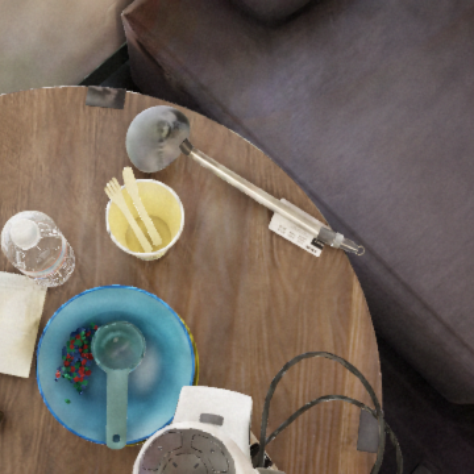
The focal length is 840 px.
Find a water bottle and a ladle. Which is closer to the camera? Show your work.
Water bottle: at (53, 249), depth ≈ 88.5 cm
Ladle: at (153, 131), depth ≈ 100.4 cm
Compare the depths: 88.5 < 100.4
Closer: water bottle
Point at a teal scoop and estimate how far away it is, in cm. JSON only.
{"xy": [117, 361], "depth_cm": 98.2}
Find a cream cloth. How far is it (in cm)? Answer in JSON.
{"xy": [1, 317], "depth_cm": 102.1}
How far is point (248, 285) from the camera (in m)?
1.033
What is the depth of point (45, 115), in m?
1.090
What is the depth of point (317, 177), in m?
1.715
